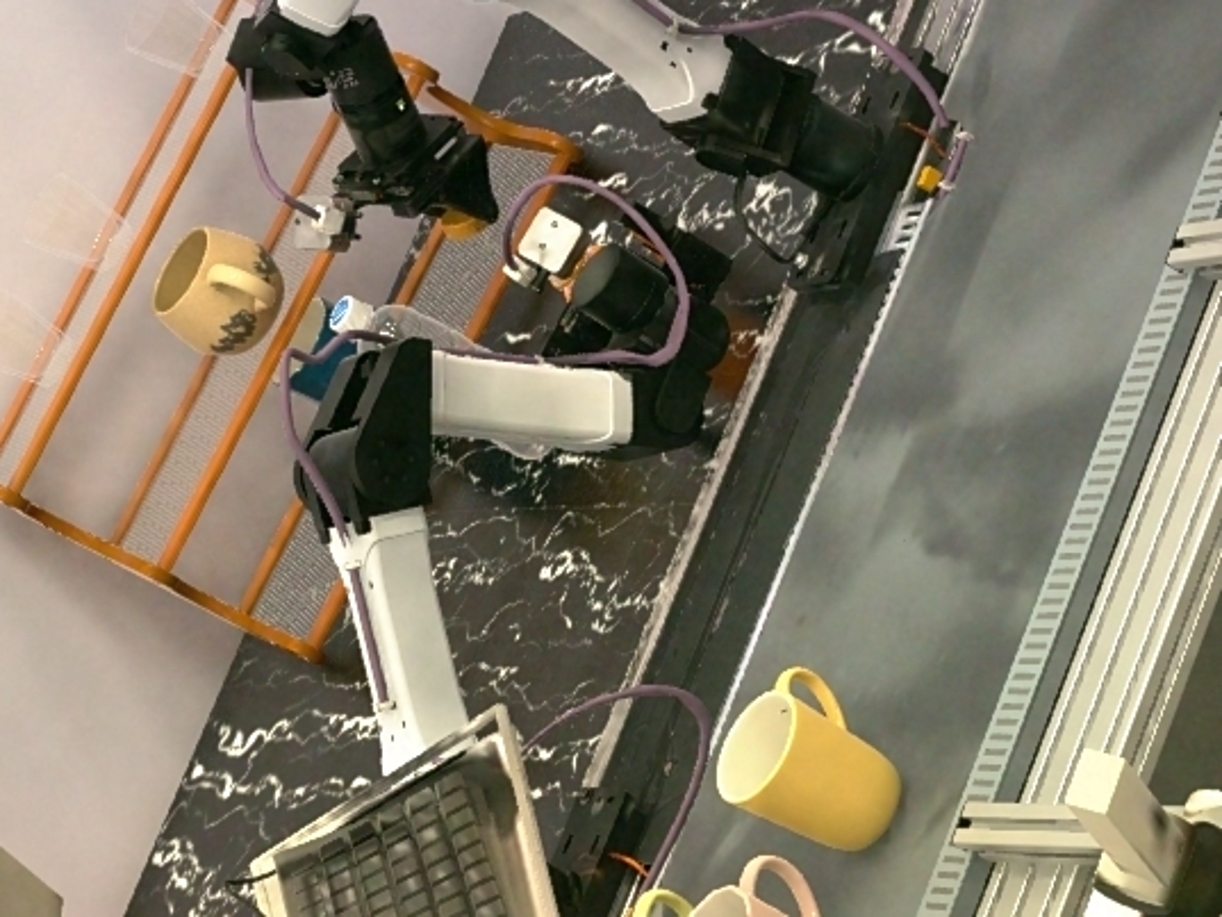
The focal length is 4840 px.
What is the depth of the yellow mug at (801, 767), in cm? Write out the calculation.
Real size ~ 12.4 cm
Endpoints: (744, 710), (875, 841)
Size in pixels = sqrt((875 - 744)**2 + (841 - 710)**2) = 185 px
Distance = focal length * real size / size in pixels = 4840 * 12.4 / 185 = 324.4 cm
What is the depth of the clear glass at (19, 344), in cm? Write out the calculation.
Real size ~ 5.5 cm
Endpoints: (2, 370), (38, 316)
Size in pixels = sqrt((38 - 2)**2 + (370 - 316)**2) = 65 px
Distance = focal length * real size / size in pixels = 4840 * 5.5 / 65 = 409.5 cm
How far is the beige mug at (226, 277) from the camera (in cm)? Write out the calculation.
Real size ~ 10.5 cm
Endpoints: (191, 347), (247, 236)
Size in pixels = sqrt((247 - 191)**2 + (347 - 236)**2) = 124 px
Distance = focal length * real size / size in pixels = 4840 * 10.5 / 124 = 409.8 cm
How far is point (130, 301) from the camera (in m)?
4.231
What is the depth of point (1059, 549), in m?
3.208
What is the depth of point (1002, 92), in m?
3.567
